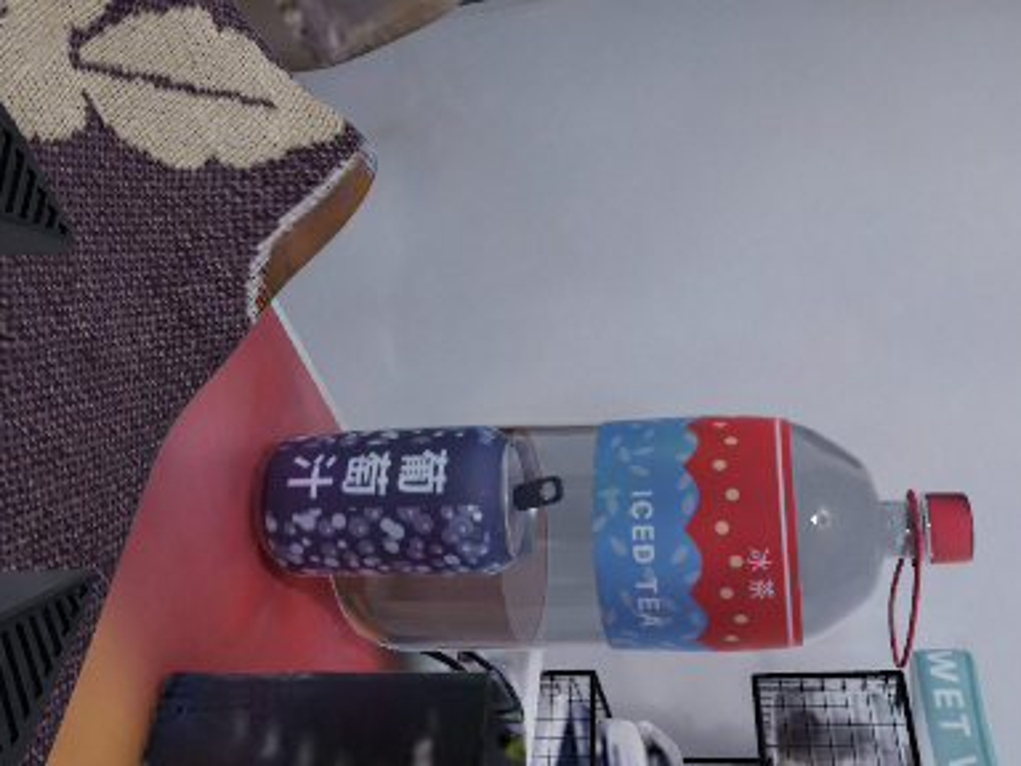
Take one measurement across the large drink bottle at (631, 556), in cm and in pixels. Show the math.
Physical size ≈ 10.6 cm
Edge pixels: (628, 648), (636, 420)
Size in pixels = sqrt((636 - 628)^2 + (648 - 420)^2) = 228 px
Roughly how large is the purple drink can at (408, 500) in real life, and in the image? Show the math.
Physical size ≈ 13.2 cm
Edge pixels: (255, 503), (560, 498)
Size in pixels = sqrt((560 - 255)^2 + (503 - 498)^2) = 305 px
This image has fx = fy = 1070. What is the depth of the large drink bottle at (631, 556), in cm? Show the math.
Depth = focal length * physical size / size in pixels = 1070 * 10.6 / 228 = 49.7 cm
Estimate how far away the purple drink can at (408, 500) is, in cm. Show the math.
Depth = focal length * physical size / size in pixels = 1070 * 13.2 / 305 = 46.3 cm
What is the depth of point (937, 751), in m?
0.702
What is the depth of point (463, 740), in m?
0.347
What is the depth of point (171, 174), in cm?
39.1
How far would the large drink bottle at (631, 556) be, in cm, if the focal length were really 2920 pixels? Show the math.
Depth = focal length * physical size / size in pixels = 2920 * 10.6 / 228 = 135.8 cm
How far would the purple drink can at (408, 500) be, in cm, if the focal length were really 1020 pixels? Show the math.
Depth = focal length * physical size / size in pixels = 1020 * 13.2 / 305 = 44.1 cm
